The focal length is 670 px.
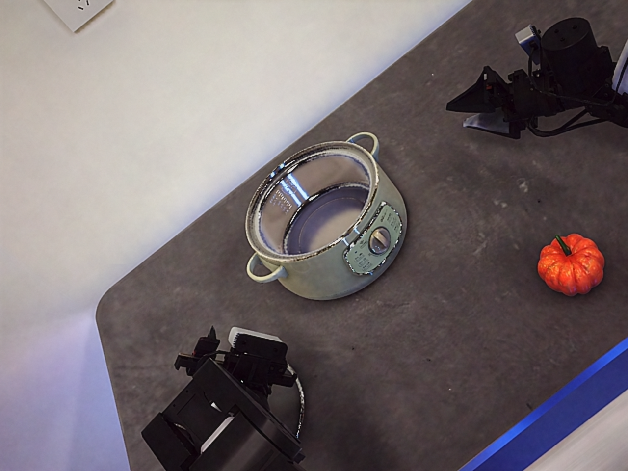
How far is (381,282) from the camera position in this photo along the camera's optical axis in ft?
3.51

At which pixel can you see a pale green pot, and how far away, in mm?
[310, 225], 1151 mm

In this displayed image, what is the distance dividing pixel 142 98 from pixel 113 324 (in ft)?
1.48

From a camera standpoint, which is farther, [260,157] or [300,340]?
[260,157]

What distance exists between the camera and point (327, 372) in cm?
101.9

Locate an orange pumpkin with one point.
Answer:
[584,263]

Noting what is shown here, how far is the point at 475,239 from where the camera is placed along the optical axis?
103.1 centimetres

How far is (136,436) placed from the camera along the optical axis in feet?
3.71

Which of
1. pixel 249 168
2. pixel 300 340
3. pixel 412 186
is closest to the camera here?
pixel 300 340

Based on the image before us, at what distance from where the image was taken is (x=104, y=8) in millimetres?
1106

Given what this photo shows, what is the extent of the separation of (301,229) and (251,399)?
62.6 cm

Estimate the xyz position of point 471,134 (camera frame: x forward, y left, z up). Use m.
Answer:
(1.165, -0.274, 0.176)

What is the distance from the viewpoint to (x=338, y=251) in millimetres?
987

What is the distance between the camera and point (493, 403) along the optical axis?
86.5cm

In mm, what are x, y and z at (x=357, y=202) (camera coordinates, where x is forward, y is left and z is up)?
(1130, -73, 56)

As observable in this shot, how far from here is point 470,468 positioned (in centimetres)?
84.7

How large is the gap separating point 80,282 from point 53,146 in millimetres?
314

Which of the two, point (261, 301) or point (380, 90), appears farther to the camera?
point (380, 90)

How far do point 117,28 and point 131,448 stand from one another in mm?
705
